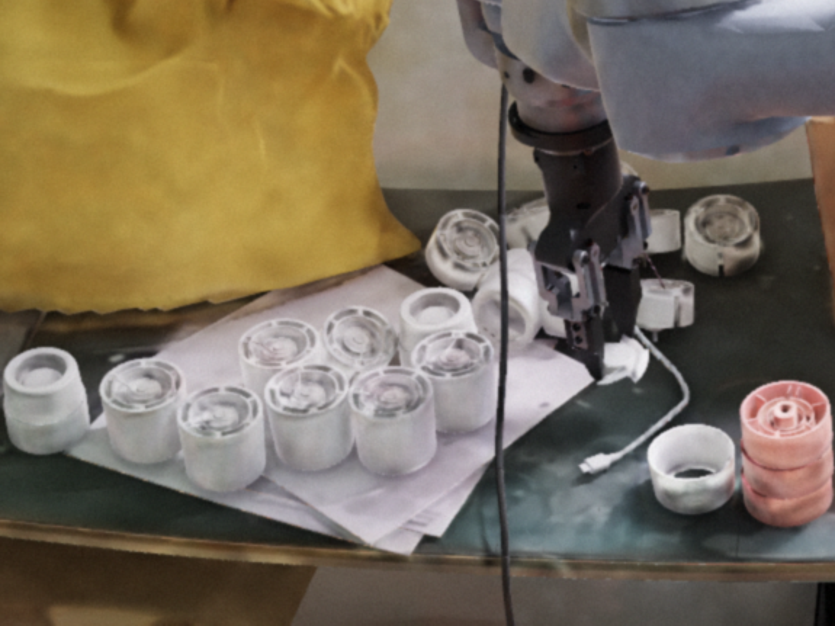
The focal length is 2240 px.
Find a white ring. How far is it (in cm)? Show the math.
Position in the image: (667, 464)
Opposite edges: (691, 424), (691, 514)
Apparent size = 514 - 424 = 90 px
Physical size ≈ 6.0 cm
Depth = focal length × physical size / apparent size = 2240 × 6.0 / 90 = 149.3 cm
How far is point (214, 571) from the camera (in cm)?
164.6
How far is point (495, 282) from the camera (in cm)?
153.4
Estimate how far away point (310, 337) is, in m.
1.502
